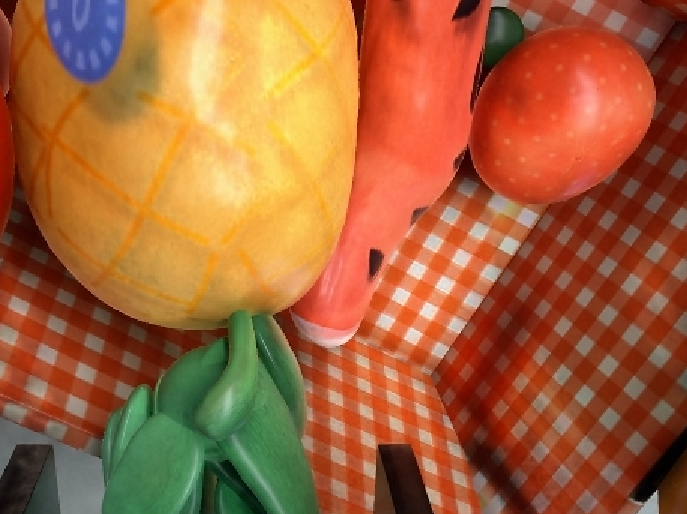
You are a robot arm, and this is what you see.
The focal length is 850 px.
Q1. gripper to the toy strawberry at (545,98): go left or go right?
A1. Right

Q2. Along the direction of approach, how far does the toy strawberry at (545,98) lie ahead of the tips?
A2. 64 millimetres

